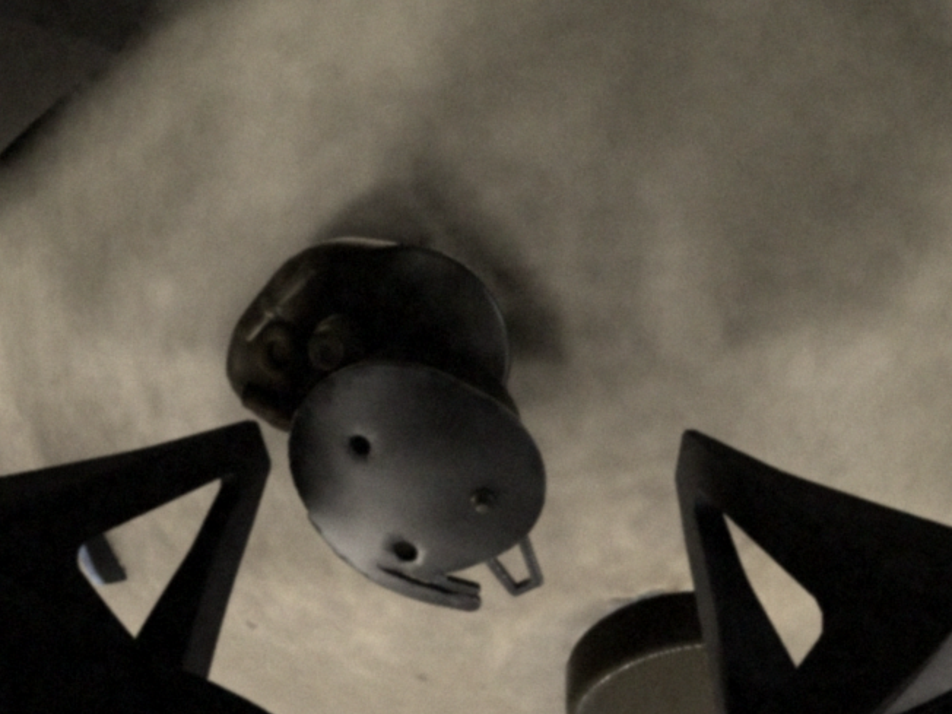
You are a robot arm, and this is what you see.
Measure the sideways offset of pixel (336, 314) from the jaws. Use a full sentence.
Seen from the wrist camera, pixel (336, 314) is offset from the fingertips by 0.026 meters to the left.
Is the pointing axis of your fingers within 0.02 meters of pixel (434, 281)? Write 1 for yes and 0 for no.
0
How far off is pixel (336, 314) from whoever took this picture? Use a full sentence.
The camera sees pixel (336, 314) at a depth of 0.100 meters.
Pixel (336, 314) relative to the end effector axis, up/down, as seen from the wrist camera? Use a full sentence.
In the wrist camera image, the vertical offset of pixel (336, 314) from the gripper's pointing line is 0.031 meters up.
